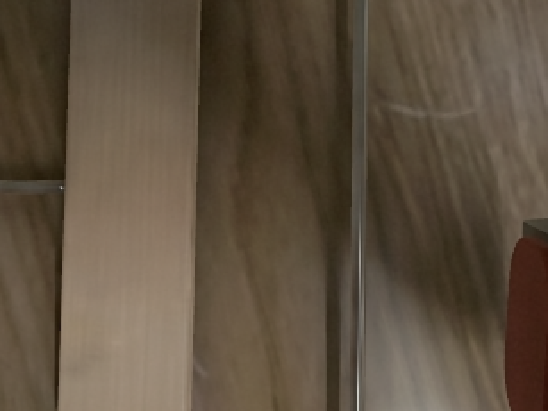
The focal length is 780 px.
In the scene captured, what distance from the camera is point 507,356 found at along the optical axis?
0.14 metres

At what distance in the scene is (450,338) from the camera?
0.18 metres

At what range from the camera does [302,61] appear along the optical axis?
0.19 meters

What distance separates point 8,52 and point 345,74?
0.259ft

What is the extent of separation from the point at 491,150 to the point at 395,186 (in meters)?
0.02

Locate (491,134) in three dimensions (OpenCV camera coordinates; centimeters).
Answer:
(5.0, -1.6, 18.5)

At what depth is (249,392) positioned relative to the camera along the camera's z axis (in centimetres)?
17.5

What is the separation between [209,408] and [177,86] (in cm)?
7.2

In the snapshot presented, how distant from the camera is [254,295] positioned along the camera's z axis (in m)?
0.18

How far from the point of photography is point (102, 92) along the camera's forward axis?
0.17 meters

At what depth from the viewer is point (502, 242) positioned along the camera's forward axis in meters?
0.18

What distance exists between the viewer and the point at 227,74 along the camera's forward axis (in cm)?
18.5

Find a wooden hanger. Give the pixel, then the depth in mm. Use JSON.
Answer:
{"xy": [115, 115], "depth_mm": 169}

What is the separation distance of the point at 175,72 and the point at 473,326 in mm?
88

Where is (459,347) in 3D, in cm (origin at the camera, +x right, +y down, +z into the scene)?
(4.2, 3.2, 17.8)
